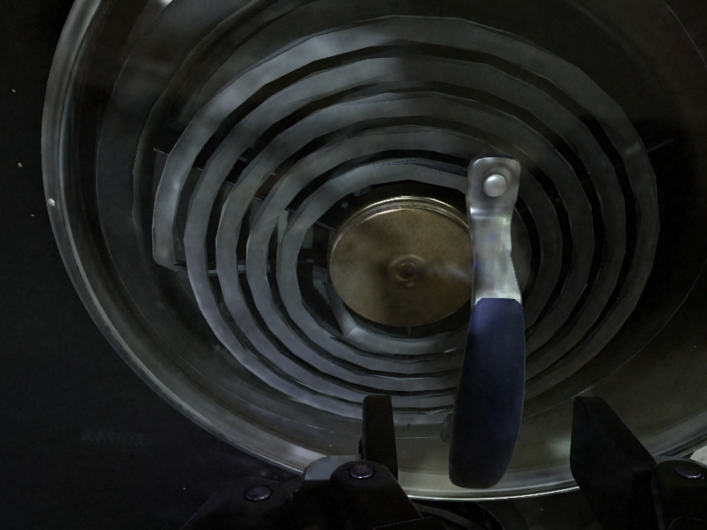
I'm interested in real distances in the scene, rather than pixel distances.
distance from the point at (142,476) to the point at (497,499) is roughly 19.7 centimeters
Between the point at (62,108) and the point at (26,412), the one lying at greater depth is the point at (26,412).
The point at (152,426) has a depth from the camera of 32.9 centimeters.
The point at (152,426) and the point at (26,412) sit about 6.3 centimeters from each other.
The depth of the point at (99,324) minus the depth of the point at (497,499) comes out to -6.0 centimeters.
